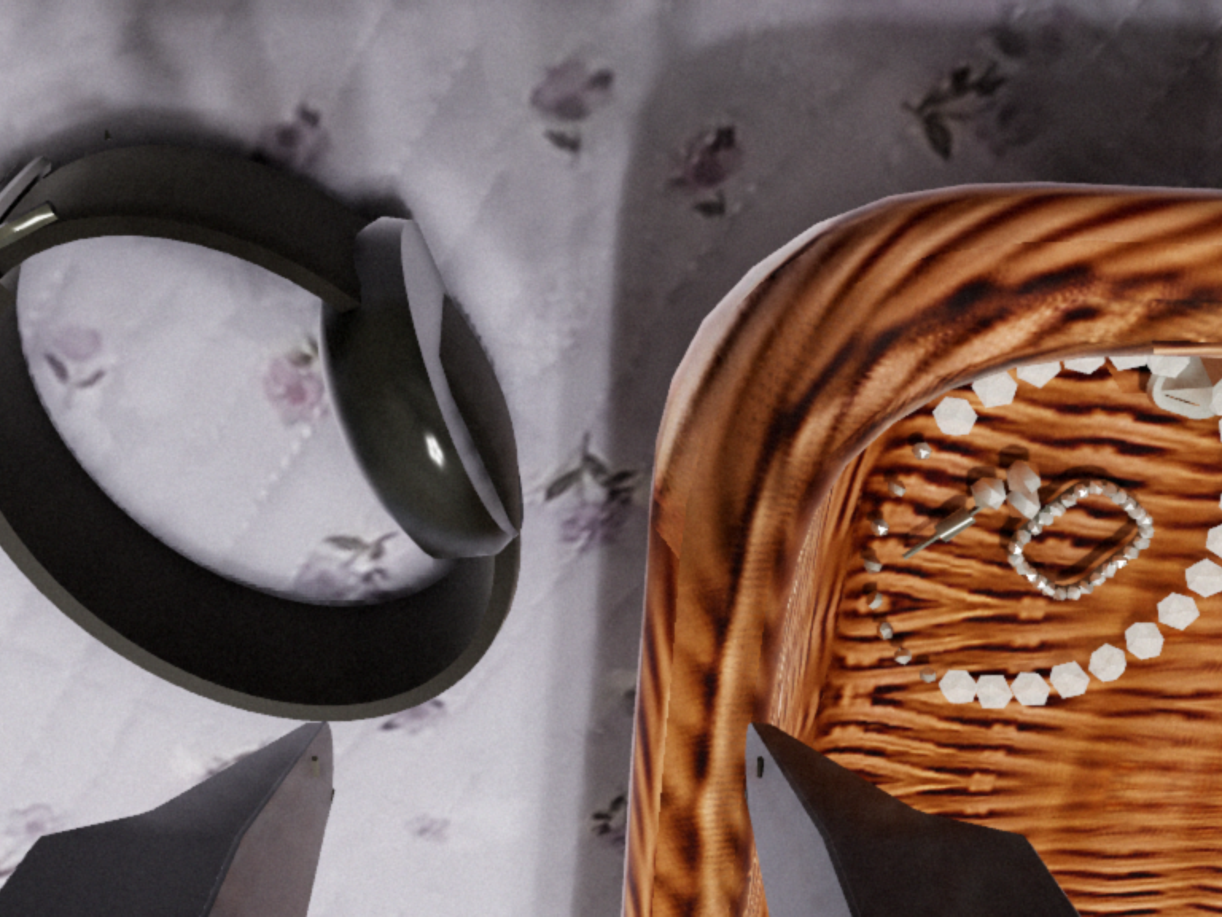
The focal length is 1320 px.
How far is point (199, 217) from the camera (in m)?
0.145
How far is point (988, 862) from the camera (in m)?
0.077
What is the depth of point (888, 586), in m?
0.196
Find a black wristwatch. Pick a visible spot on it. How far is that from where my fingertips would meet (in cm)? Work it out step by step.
Where the fingertips would meet: at (543, 755), depth ≈ 11.6 cm
Black wristwatch: at (436, 411), depth ≈ 14.8 cm
Ahead = object depth - fingertip depth = 14.8 - 11.6 = 3.2 cm
Right of the fingertips ≈ -1.2 cm
Down from the fingertips ≈ -3.1 cm
Straight-line distance = √(ahead² + right² + down²) = √(3.2² + (-1.2)² + (-3.1)²) = 4.6 cm
